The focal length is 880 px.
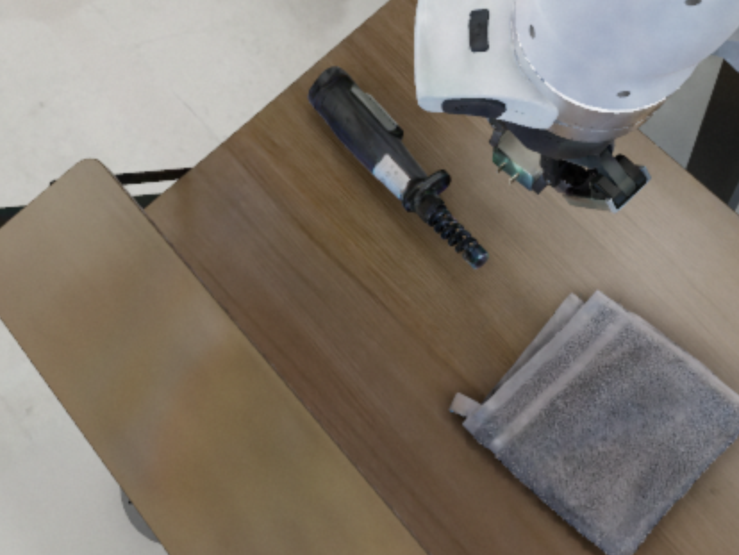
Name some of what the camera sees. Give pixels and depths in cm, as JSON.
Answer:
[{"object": "gray towel", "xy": [591, 443], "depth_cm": 74.2}]

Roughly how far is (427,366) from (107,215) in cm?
31.2

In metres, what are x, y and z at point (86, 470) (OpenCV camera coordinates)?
(-0.496, 0.338, 1.589)

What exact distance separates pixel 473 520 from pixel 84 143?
4.279ft

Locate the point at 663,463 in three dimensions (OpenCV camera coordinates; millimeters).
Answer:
(242, 153, 728)

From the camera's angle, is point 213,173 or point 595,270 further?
point 213,173

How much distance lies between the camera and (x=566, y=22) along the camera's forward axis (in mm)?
337

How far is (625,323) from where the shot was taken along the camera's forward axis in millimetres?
768

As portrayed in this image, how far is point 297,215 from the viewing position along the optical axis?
87.6 cm

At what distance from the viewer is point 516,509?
0.760 metres

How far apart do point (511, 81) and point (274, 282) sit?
0.491 metres

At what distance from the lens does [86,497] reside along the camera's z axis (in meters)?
1.575

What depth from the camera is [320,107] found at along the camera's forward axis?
34.29 inches

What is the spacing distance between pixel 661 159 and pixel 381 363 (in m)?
0.327

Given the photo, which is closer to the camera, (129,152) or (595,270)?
(595,270)

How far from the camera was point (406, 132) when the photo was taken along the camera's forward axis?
0.880 metres

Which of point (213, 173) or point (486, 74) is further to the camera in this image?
point (213, 173)

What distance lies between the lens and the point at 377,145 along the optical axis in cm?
82.7
